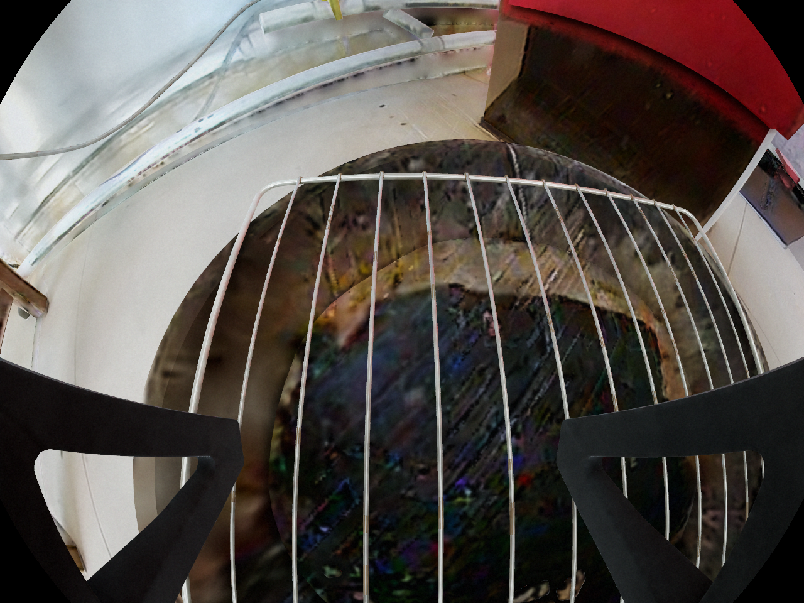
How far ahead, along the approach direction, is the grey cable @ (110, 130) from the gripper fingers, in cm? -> 12.9 cm
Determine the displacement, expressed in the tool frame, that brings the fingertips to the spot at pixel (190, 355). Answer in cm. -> Left by 9.8 cm; up by 1.6 cm; forward by 4.6 cm
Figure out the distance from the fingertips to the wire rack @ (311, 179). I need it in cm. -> 14.9 cm
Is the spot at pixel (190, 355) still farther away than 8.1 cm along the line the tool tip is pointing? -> No
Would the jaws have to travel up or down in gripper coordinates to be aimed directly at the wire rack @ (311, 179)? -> Up
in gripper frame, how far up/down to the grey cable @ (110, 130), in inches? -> Up by 9.8 in
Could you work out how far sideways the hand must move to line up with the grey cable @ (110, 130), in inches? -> Left by 13.7 in
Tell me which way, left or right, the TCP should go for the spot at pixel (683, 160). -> Right
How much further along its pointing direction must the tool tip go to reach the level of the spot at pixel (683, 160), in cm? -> 10.2 cm
